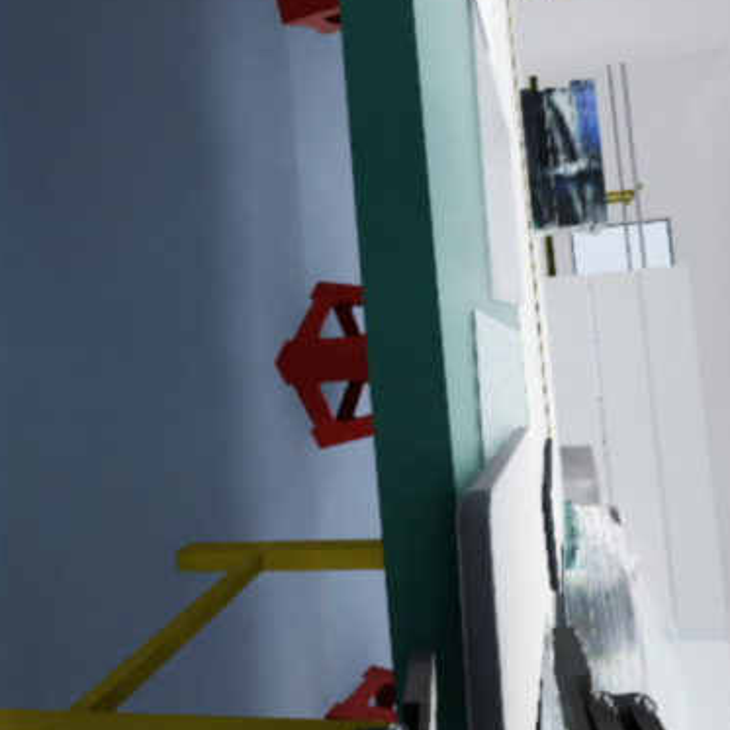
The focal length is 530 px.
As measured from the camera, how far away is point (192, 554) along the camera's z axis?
124.1 centimetres

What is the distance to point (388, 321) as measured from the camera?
0.197m

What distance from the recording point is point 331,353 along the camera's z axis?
156.9 centimetres

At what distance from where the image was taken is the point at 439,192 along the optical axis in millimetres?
198

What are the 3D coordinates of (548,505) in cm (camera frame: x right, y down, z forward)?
(22.7, 14.8, 60.8)

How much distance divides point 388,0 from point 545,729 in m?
0.438

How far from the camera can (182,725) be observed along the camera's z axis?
750 millimetres

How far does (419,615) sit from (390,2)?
0.224m

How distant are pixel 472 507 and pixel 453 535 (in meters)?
0.026

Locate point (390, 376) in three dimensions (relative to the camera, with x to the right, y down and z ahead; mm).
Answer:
(16, 0, 200)

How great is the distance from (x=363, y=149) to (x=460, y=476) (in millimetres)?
128

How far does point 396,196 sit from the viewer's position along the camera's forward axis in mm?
189

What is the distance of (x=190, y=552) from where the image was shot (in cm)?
124.2

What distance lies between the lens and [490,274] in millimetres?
323
